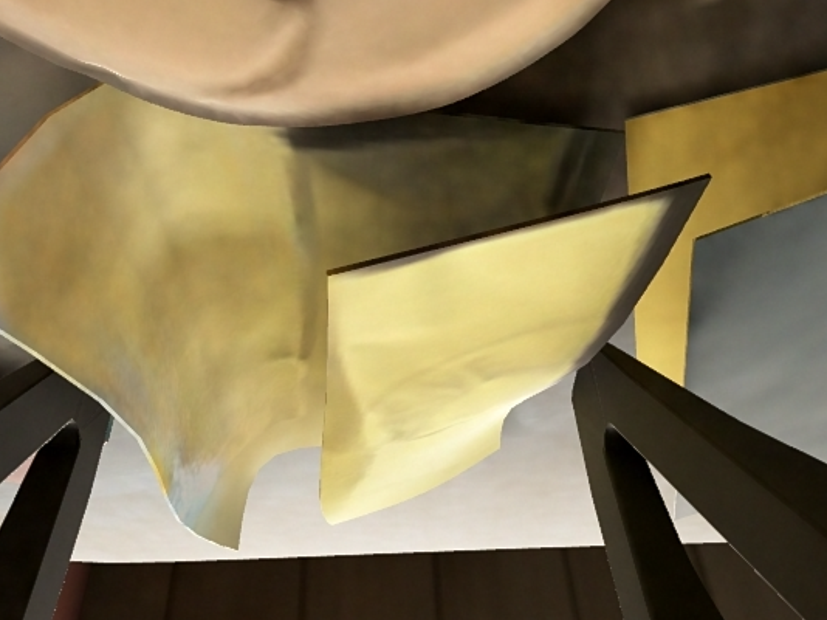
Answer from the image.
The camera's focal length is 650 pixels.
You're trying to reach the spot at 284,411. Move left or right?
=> left
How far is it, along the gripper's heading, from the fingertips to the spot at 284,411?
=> 19 mm
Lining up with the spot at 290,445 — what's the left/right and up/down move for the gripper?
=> 15 mm left, 49 mm down
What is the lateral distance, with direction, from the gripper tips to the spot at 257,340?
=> 16 mm left
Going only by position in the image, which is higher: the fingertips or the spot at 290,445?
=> the fingertips
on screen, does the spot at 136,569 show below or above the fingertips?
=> below
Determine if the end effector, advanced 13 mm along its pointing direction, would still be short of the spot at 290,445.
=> yes
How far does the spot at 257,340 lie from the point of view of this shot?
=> 119 mm
